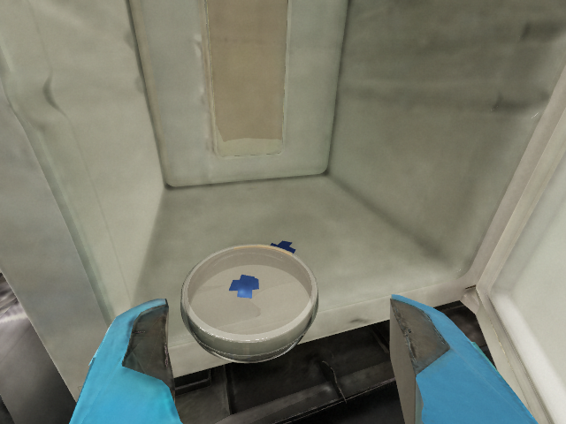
How much distance separates the camera from the clear petri dish at column 245, row 309? No need to be exact.
16 centimetres
depth of the spot at column 240, row 154 relative to the spot at column 489, row 151, how much more
No need to be exact.
19 centimetres
From the clear petri dish at column 245, row 309, how far is the spot at column 86, row 180? No need to be exact.
11 centimetres
which is deeper the spot at column 560, row 128 or the spot at column 189, row 232
The spot at column 189, row 232
What's the camera depth reading for the spot at column 86, row 180? No need to be exact.
13 centimetres
Of the spot at column 167, row 87 and the spot at column 14, row 64, which has the smaller depth?
The spot at column 14, row 64
Checking: how far is the spot at column 240, row 154 from the spot at column 489, row 151? No need to be exact.
29 centimetres
